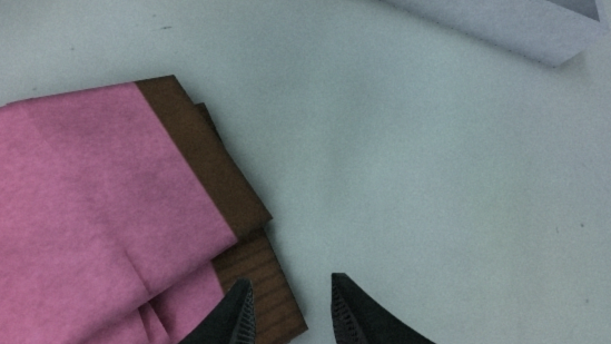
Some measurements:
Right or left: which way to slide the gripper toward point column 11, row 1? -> left
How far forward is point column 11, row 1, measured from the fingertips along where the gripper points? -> about 10.1 centimetres
